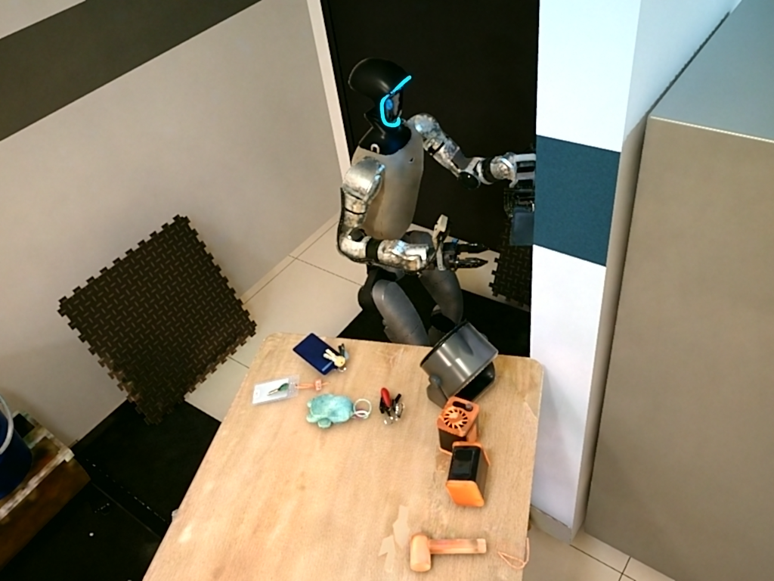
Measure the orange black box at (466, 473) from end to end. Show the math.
Actual size ≈ 12.2 cm
Opposite edges: (462, 505), (472, 441)
Size in pixels = sqrt((472 - 462)^2 + (505 - 441)^2) = 65 px
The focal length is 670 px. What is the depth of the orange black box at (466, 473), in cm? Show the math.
Depth = focal length * actual size / size in pixels = 670 * 12.2 / 65 = 125.8 cm
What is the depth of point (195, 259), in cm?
260.6
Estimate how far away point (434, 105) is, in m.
2.69
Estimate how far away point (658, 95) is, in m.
1.16
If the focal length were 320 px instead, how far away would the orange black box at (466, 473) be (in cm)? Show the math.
Depth = focal length * actual size / size in pixels = 320 * 12.2 / 65 = 60.1 cm
